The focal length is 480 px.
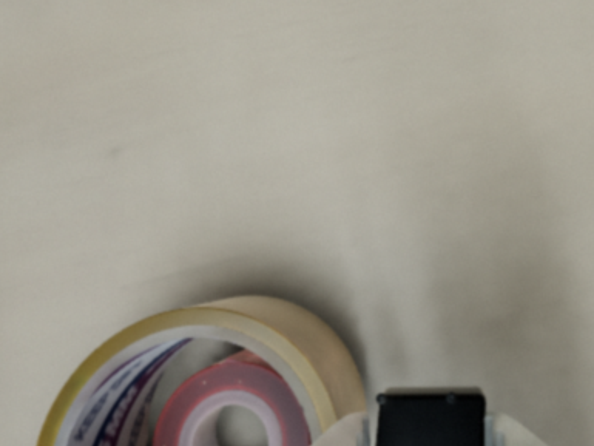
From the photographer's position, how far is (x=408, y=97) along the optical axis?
7.89 inches

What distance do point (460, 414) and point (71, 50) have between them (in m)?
0.226

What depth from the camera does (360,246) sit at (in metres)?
0.203

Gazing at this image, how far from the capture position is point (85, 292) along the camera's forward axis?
0.238m

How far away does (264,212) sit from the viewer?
21.7 centimetres

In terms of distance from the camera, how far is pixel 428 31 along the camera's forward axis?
19.9 cm

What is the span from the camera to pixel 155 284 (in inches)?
9.03

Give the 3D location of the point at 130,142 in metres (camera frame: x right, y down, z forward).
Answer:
(-0.063, -0.037, 0.238)

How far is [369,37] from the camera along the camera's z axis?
0.681ft

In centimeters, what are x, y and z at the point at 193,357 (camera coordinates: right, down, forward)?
(-3.3, 5.1, 22.2)

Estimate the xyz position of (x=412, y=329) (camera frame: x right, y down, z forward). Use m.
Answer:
(0.050, 0.042, 0.194)

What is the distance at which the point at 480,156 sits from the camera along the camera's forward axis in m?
0.189

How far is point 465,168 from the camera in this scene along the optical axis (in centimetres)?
19.1
